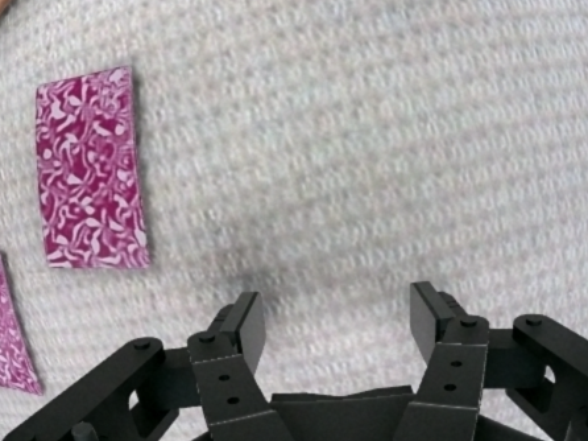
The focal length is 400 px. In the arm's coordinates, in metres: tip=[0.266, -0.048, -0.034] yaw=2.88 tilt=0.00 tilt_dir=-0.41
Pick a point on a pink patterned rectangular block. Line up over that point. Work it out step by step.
Pink patterned rectangular block: pixel (71, 119)
Spot straight below the gripper: (336, 300)
Gap right in the image ≈ -0.113 m
Gap up in the image ≈ 0.085 m
Image right, in the arm's axes = (cos(yaw), sin(yaw)) = (cos(2.88), sin(2.88)) = (-0.966, 0.259)
Image up, in the arm's axes = (-sin(yaw), cos(yaw)) = (-0.259, -0.966)
Move = gap right · image right + gap up · image up = -0.113 · (-0.966, 0.259) + 0.085 · (-0.259, -0.966) = (0.087, -0.111) m
Target = tip + move = (0.266, -0.048) + (0.087, -0.111) = (0.353, -0.159) m
Distance to move = √(0.087² + (-0.111)²) = 0.141 m
Lined up already (within 0.02 m)? 0.141 ≥ 0.02, so no
